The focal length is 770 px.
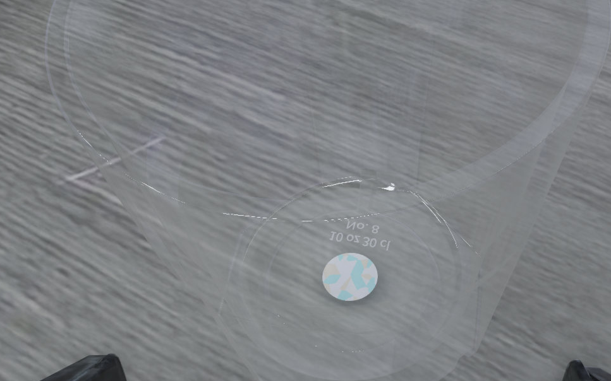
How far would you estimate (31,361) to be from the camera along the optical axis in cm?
18.4

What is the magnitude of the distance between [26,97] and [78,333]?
86 millimetres

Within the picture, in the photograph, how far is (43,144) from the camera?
0.23 metres

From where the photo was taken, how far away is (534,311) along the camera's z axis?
17.9 cm

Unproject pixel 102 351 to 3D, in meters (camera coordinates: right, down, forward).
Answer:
(-0.048, 0.038, 0.184)

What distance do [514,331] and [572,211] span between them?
1.52 inches

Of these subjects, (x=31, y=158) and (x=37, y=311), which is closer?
(x=37, y=311)

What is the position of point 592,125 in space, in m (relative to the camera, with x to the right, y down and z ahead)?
(0.080, -0.018, 0.211)

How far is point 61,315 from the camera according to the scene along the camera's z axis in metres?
0.19

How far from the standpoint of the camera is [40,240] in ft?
0.67

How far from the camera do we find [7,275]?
19.9cm

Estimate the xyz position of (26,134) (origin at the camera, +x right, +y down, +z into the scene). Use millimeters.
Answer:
(-82, -16, 229)

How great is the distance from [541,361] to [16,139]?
158 mm

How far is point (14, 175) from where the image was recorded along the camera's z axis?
22.0 centimetres

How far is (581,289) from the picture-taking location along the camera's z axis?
181 millimetres

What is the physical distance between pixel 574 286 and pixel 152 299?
0.10 metres

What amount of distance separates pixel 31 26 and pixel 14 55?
0.01 meters

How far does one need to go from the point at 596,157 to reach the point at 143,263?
12.3 centimetres

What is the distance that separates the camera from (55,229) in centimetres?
20.7
